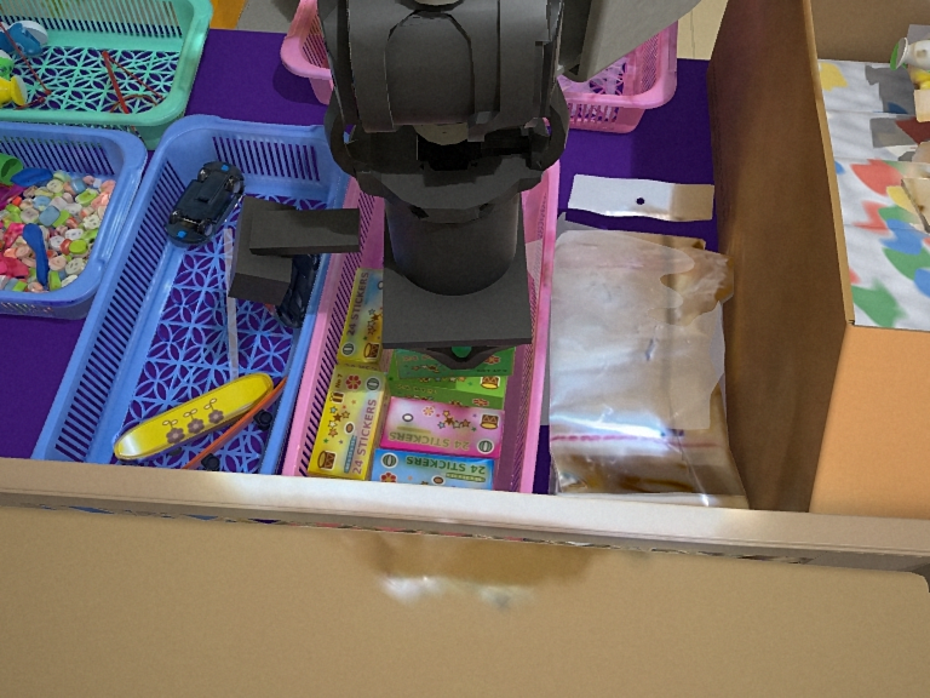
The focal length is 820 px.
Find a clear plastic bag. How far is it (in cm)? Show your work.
Position in the image: (642, 433)
Edges: (546, 351), (724, 366)
Apparent size = √((724 - 546)² + (366 - 351)²) = 179 px
True size ≈ 10.0 cm
Depth = focal length × true size / apparent size = 820 × 10.0 / 179 = 45.8 cm
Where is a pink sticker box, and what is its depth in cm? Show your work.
Position in the image: (408, 424)
Edges: (382, 428), (501, 443)
Apparent size = √((501 - 382)² + (443 - 428)²) = 120 px
True size ≈ 6.6 cm
Depth = focal length × true size / apparent size = 820 × 6.6 / 120 = 45.1 cm
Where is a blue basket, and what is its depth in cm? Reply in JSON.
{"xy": [121, 152], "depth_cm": 54.4}
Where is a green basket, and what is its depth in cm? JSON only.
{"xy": [193, 18], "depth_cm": 59.9}
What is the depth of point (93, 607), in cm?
31.2
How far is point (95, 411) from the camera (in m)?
0.486
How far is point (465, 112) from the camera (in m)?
0.265
